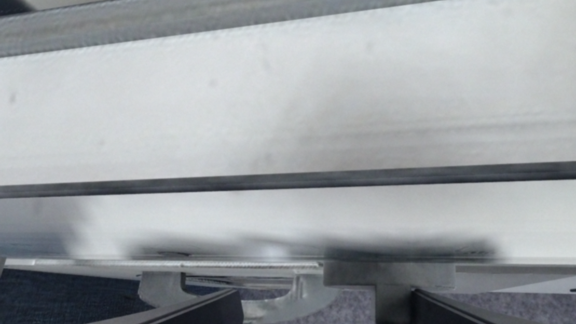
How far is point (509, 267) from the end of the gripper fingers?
10 centimetres
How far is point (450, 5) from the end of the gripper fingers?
8 centimetres
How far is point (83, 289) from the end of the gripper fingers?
44 centimetres
